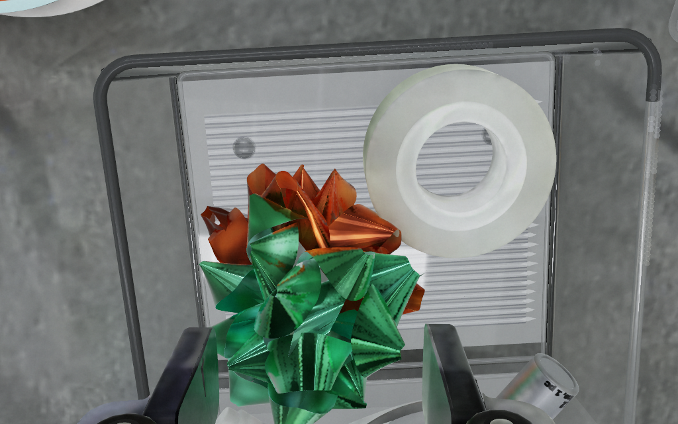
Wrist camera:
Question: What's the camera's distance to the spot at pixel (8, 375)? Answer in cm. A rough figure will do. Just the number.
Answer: 24

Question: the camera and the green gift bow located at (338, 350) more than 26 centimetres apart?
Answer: Nope.

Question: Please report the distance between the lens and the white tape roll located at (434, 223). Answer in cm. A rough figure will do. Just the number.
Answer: 20

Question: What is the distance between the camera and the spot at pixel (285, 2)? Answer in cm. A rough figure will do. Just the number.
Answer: 20

